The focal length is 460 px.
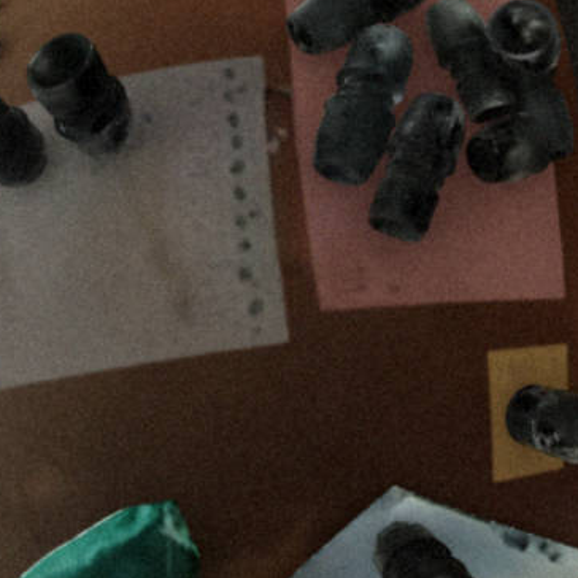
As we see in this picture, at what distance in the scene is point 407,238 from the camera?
0.931ft

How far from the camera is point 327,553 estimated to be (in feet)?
0.85

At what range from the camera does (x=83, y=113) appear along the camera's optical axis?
22.2 centimetres

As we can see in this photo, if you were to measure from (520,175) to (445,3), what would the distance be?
5.57 inches

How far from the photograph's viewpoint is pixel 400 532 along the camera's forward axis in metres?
0.24

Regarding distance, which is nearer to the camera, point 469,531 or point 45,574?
point 45,574

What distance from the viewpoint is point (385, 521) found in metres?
0.27

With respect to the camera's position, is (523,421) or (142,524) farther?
(523,421)

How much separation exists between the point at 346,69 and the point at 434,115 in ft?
0.20

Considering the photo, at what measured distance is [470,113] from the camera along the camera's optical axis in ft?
0.94

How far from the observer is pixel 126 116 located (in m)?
0.26

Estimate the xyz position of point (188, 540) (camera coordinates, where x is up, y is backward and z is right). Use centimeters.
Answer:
(-11.1, -18.3, -5.1)

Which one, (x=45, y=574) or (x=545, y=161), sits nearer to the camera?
(x=45, y=574)

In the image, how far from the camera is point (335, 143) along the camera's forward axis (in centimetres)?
25.8

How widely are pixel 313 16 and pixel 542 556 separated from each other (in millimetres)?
429

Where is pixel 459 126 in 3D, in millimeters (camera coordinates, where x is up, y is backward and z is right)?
(108, -266, 102)

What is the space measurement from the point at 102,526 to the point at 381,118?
0.875 ft
